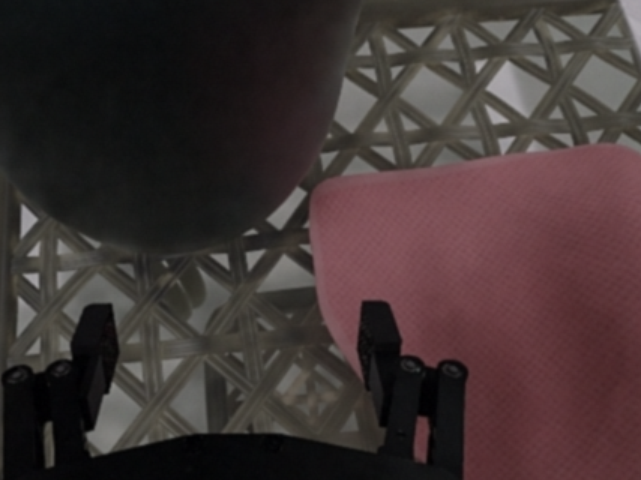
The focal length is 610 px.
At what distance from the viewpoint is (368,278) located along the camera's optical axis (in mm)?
249

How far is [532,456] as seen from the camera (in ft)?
0.720

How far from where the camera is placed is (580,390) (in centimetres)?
21.3

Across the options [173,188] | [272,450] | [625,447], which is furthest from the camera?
[625,447]

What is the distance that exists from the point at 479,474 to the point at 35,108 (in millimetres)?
191

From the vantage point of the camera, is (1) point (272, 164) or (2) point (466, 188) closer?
(1) point (272, 164)

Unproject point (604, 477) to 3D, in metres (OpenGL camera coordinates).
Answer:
(0.091, -0.077, -0.208)

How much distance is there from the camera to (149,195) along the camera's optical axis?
0.567 ft

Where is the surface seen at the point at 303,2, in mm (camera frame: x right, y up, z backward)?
(-4, 49, -125)

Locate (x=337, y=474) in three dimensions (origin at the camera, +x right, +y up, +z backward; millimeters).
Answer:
(3, -46, -120)

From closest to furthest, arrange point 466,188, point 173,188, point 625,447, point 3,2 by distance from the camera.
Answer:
point 3,2, point 173,188, point 625,447, point 466,188

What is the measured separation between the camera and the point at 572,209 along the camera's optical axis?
0.234m

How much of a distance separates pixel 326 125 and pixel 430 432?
0.107 m

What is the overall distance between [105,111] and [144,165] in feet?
0.091

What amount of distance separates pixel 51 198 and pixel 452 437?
0.443 feet

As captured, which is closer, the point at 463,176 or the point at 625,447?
the point at 625,447

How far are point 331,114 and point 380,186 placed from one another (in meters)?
0.053

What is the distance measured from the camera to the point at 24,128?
138 mm

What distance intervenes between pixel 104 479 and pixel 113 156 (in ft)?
0.250

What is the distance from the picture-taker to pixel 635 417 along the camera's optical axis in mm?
205

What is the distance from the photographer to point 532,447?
0.721 ft

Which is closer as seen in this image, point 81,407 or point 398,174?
point 81,407

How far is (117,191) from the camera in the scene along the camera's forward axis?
16.9 cm
